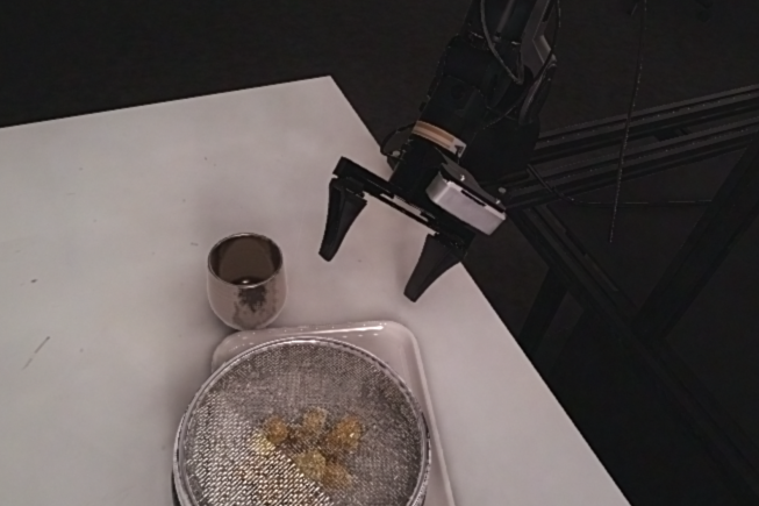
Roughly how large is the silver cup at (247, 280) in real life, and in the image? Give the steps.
True size ≈ 9.2 cm
Opposite edges: (247, 232), (247, 330)
Size in the image = 330 - 232 = 98 px
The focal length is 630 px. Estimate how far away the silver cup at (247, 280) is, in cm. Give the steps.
Depth = focal length × true size / size in the image = 630 × 9.2 / 98 = 59.1 cm
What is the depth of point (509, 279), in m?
1.722
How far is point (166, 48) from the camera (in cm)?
225.6
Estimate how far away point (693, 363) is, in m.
0.688
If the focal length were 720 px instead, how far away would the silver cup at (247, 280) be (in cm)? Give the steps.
Depth = focal length × true size / size in the image = 720 × 9.2 / 98 = 67.6 cm
